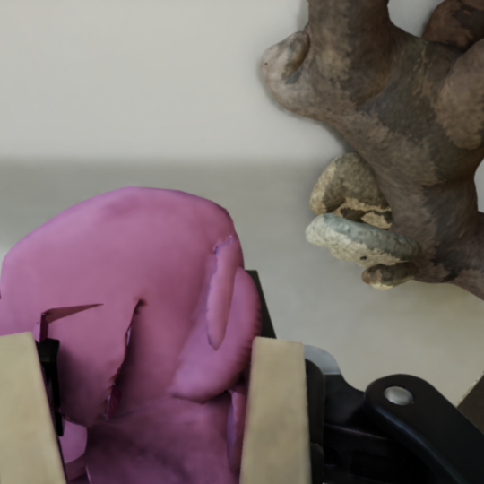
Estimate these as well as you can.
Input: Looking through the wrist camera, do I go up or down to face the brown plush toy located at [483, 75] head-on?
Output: Up.
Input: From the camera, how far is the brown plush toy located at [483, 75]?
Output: 27.2 cm.
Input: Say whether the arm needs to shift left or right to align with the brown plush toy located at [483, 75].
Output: Right.
